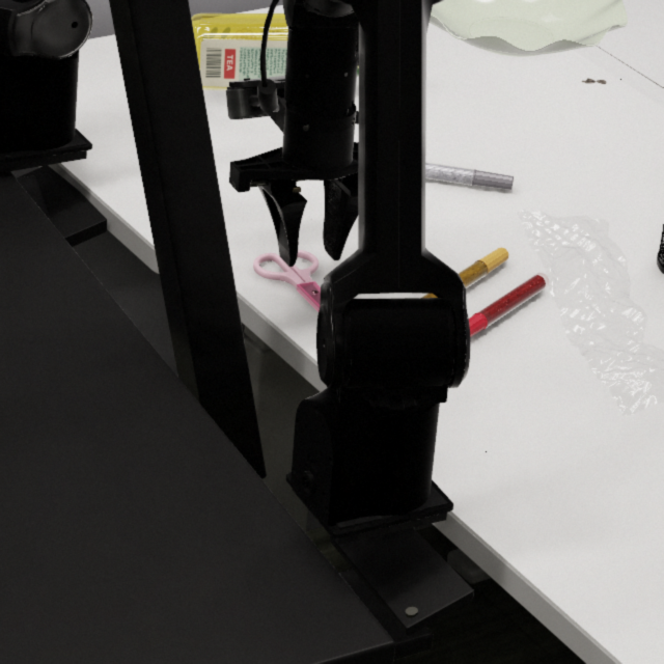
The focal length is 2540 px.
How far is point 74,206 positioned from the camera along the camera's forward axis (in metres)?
2.250

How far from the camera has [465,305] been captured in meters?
1.705

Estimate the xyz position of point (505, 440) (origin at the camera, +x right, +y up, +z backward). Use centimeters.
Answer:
(13.3, -8.3, -194.6)

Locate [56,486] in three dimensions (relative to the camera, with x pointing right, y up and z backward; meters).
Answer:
(-0.198, -0.111, -1.829)

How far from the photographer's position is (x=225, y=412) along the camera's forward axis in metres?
2.019

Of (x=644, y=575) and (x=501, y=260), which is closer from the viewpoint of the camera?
(x=644, y=575)

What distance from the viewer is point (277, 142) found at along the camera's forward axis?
7.744 ft

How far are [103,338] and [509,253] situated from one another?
0.403 meters

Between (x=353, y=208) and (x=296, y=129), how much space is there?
0.293ft

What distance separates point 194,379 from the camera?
78.64 inches

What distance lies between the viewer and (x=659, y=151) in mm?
2410

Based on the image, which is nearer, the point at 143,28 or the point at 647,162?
the point at 143,28

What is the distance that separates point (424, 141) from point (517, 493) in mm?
318

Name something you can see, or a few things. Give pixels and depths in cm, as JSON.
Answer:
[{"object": "red glitter glue tube", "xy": [501, 303], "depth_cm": 210.0}, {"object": "gold glitter glue tube", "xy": [471, 278], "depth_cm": 214.0}, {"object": "pink scissors", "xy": [300, 276], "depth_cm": 213.0}, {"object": "silver glitter glue tube", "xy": [432, 169], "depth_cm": 230.9}]

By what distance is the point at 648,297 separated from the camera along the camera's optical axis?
2.161 metres

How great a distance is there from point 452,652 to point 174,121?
1218mm

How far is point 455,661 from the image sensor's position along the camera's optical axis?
9.592ft

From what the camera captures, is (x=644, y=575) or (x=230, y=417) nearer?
(x=644, y=575)
